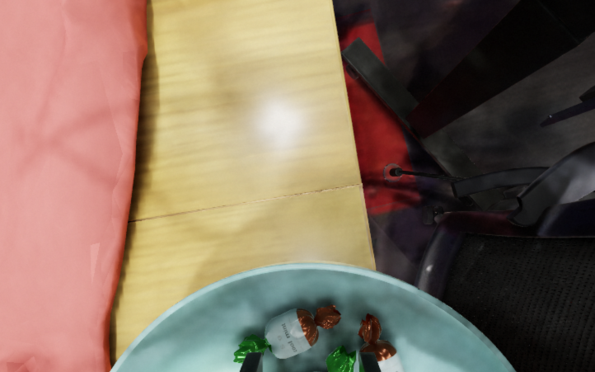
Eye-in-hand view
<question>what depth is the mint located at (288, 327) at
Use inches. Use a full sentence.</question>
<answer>The mint located at (288, 327) sits 6.0 inches from the camera.</answer>
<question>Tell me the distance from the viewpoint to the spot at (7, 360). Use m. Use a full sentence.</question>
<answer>The distance from the camera to the spot at (7, 360) is 0.165 meters.</answer>
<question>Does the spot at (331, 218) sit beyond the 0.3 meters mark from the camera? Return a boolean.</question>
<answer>False</answer>
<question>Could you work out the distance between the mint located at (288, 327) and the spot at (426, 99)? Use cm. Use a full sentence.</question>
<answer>The distance of the mint located at (288, 327) from the spot at (426, 99) is about 62.1 centimeters.</answer>
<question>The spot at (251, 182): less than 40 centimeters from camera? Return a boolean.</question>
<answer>True</answer>
